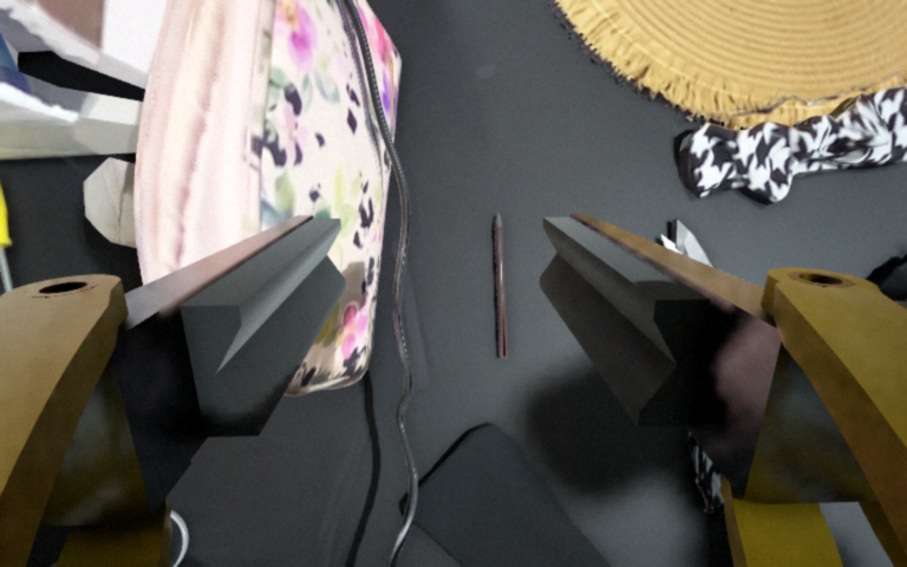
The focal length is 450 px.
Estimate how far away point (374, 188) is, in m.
0.24
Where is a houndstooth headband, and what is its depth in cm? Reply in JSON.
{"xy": [883, 128], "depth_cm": 29.4}
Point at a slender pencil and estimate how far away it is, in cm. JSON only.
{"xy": [500, 253], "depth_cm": 29.2}
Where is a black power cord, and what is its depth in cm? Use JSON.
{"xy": [405, 238], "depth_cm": 24.4}
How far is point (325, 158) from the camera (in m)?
0.19
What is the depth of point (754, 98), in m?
0.31
